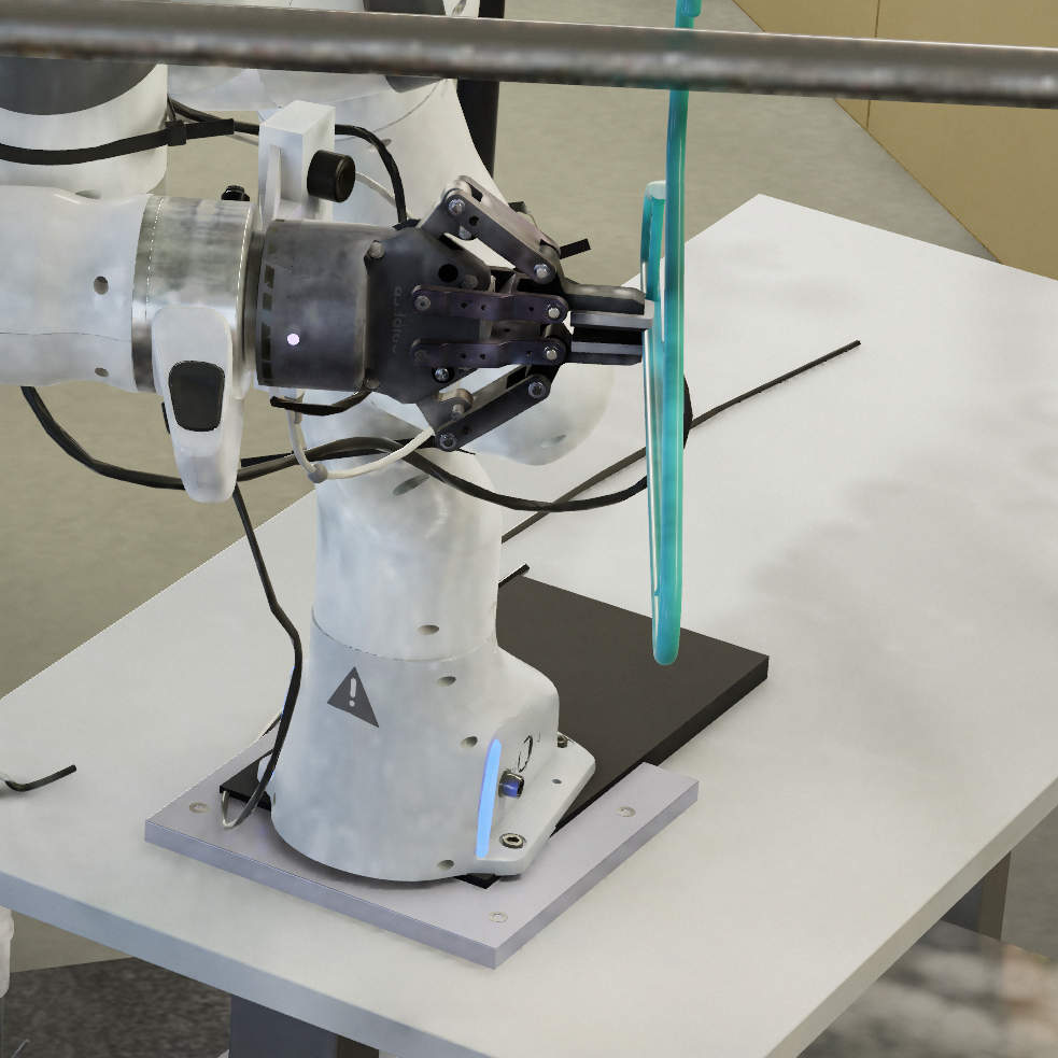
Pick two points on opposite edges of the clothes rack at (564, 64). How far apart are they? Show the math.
Physical size ≈ 2.5 cm
Edge pixels: (687, 90), (690, 28)
Size in the image = √((690 − 687)² + (90 − 28)²) = 62 px
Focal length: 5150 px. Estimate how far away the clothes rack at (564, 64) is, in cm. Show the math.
Depth = focal length × physical size ÷ size in the image = 5150 × 2.5 ÷ 62 = 207.7 cm
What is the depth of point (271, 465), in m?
2.764
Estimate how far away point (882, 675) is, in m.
3.405
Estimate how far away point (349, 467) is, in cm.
301.1
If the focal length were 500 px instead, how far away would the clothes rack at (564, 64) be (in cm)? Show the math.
Depth = focal length × physical size ÷ size in the image = 500 × 2.5 ÷ 62 = 20.2 cm
